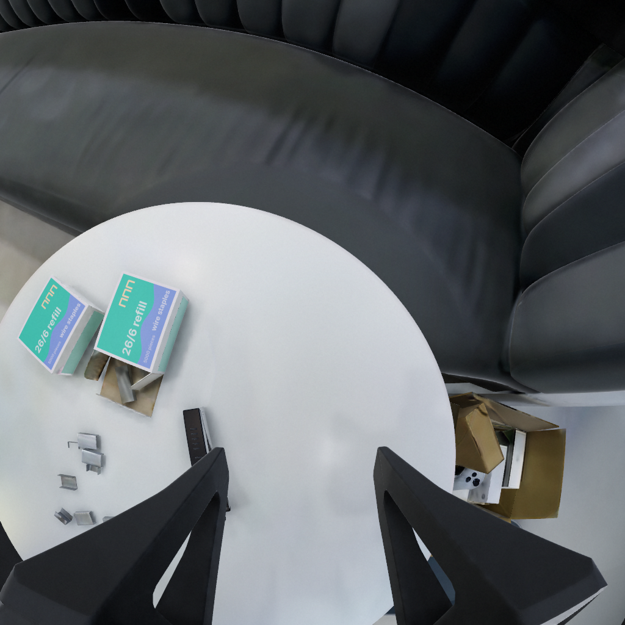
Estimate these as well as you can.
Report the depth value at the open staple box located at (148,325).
218 mm.
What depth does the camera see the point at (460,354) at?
Close to 421 mm.
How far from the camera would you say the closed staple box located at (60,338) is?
About 203 mm.
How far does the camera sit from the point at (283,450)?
Depth: 246 mm.
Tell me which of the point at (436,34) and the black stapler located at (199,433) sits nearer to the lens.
The nearer one is the black stapler located at (199,433).
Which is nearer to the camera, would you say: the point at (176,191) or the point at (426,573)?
The point at (426,573) is the nearer one.
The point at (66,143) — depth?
It's 361 mm away.
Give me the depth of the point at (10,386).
About 212 mm.
